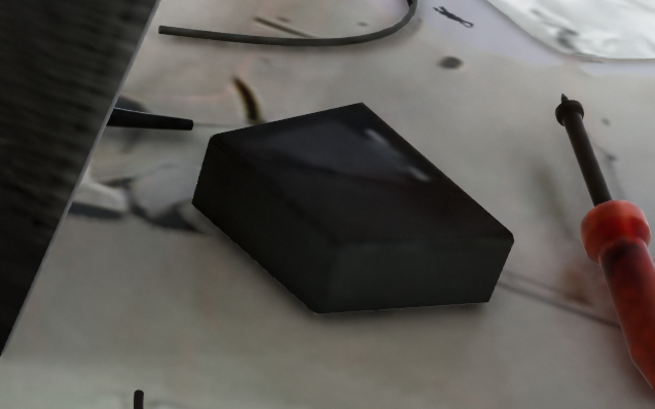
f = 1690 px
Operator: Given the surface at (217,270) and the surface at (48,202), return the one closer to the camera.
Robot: The surface at (48,202)
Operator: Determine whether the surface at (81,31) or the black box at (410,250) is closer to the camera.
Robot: The surface at (81,31)
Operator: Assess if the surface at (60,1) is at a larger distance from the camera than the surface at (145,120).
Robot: No
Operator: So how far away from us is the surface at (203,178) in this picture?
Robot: About 64.1 cm
